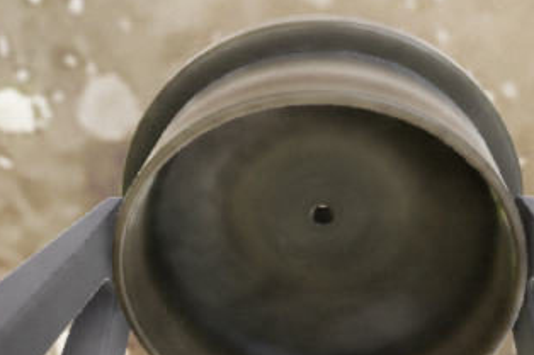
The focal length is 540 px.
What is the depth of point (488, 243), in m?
0.108
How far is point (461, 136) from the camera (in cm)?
8.1
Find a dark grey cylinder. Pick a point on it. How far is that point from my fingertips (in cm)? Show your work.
Where the fingertips would meet: pixel (321, 219), depth: about 10.4 cm
Dark grey cylinder: pixel (252, 342), depth: about 12.2 cm
Ahead = object depth - fingertip depth = 12.2 - 10.4 = 1.8 cm
Right of the fingertips: about -1.6 cm
Down from the fingertips: about 2.9 cm
Distance = sqrt(ahead^2 + right^2 + down^2) = sqrt(1.8^2 + (-1.6)^2 + 2.9^2) = 3.8 cm
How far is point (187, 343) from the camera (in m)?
0.110
